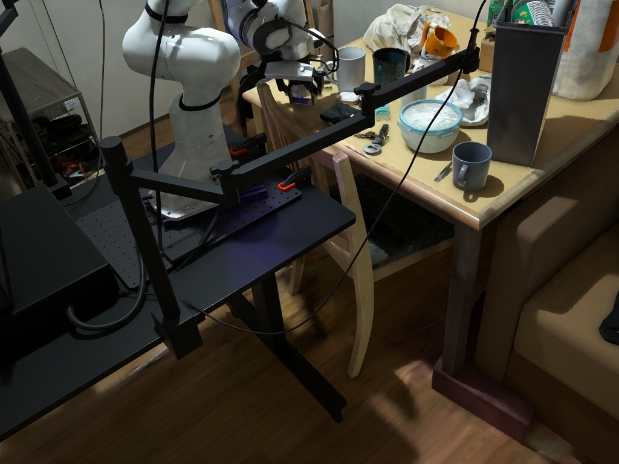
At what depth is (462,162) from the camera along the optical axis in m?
1.334

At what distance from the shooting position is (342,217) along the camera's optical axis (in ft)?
4.416

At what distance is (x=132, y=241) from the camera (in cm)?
132.3

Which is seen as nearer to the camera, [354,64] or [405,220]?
[354,64]

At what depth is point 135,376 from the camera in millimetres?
2008

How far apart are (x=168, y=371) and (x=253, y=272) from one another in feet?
3.097

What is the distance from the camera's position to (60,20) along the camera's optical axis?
105.55 inches

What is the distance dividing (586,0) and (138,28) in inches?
43.45

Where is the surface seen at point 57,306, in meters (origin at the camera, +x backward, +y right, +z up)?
(-1.133, -0.487, -0.143)

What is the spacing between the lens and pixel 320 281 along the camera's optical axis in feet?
7.458

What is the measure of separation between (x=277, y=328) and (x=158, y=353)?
0.498m

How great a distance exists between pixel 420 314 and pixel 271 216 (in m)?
0.950

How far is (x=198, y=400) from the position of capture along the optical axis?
1918 mm

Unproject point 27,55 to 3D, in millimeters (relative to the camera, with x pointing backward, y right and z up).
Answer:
(-2534, -1220, 765)

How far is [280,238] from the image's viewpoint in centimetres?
131.0

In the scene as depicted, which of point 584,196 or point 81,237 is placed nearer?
point 81,237

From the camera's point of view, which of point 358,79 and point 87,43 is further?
point 87,43
